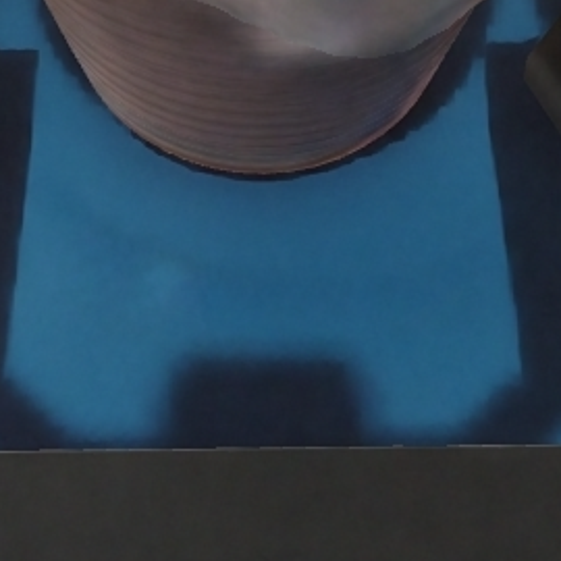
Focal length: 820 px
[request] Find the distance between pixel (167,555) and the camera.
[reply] 1 in
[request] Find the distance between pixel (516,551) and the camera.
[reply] 1 in
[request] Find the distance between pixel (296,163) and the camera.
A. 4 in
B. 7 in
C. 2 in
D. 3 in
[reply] A
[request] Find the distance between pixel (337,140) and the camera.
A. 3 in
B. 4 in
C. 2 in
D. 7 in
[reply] B
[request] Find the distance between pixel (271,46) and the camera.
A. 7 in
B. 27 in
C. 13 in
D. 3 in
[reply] D
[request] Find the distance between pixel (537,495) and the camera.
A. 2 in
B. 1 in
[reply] B
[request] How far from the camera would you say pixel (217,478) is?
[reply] 1 in
